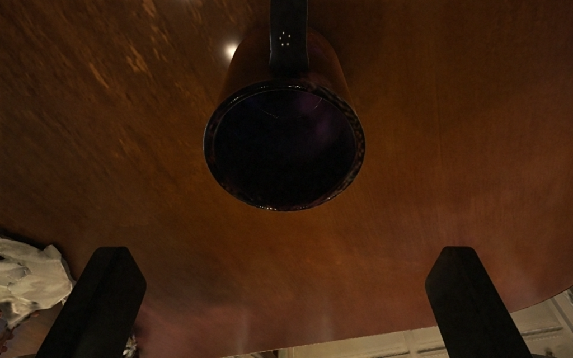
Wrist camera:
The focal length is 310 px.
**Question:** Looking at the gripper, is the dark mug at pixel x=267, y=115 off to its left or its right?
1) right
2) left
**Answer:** 2

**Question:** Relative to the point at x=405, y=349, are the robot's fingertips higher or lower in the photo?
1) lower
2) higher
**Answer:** 2

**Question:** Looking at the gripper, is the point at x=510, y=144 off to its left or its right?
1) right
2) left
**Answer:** 1

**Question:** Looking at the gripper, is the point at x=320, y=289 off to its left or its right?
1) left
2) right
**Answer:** 2

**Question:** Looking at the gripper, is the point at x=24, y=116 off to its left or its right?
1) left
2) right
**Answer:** 1

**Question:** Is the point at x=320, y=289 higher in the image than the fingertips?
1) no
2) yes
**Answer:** 1

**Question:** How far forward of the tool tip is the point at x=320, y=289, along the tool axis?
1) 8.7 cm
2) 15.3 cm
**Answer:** 2

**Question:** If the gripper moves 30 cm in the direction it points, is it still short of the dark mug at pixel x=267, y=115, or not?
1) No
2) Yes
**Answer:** 1

